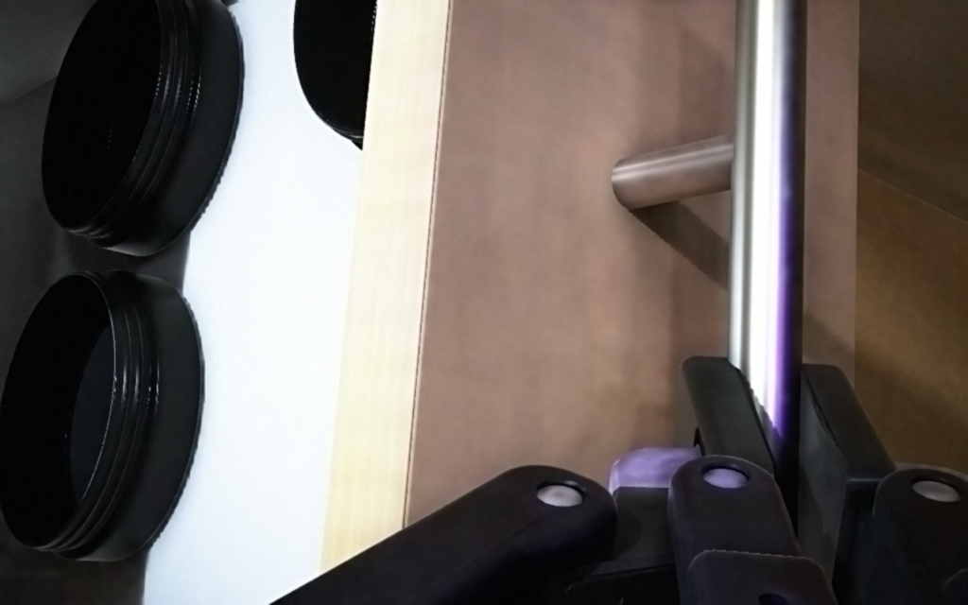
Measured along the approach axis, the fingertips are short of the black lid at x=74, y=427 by 21.3 cm.
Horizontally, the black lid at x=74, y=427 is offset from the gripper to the left.
